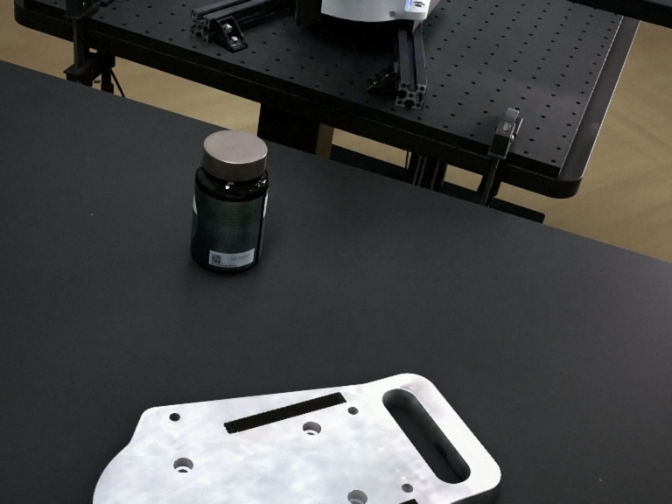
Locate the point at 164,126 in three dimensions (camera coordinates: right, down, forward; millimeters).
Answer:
(-183, -134, 1137)

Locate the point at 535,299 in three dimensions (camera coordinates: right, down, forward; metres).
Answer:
(0.184, 0.044, 0.979)

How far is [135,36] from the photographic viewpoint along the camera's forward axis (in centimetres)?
120.9

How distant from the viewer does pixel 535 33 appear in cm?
137.3

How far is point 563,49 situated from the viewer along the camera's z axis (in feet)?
4.42

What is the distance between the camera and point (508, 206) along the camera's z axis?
242.6 centimetres

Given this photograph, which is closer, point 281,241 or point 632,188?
point 281,241

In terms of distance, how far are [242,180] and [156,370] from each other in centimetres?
17.4

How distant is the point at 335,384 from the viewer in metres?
0.85

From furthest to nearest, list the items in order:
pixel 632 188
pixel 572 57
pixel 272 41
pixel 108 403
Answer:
pixel 632 188 → pixel 572 57 → pixel 272 41 → pixel 108 403

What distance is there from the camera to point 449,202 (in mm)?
1093

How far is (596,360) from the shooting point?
0.92 m

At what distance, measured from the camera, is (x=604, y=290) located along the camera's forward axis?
100.5 cm

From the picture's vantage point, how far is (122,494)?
708mm

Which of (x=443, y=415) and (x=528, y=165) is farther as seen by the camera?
(x=528, y=165)

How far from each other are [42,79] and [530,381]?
0.65 m

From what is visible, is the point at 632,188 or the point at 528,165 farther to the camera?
the point at 632,188

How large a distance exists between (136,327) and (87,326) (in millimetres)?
39

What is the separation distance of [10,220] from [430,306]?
38.9cm

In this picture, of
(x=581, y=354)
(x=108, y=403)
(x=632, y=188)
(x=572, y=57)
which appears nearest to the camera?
(x=108, y=403)

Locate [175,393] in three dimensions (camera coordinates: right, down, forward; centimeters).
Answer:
(-12.4, 10.9, 81.9)

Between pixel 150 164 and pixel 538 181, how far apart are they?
0.41 metres

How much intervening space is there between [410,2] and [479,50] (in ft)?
0.41
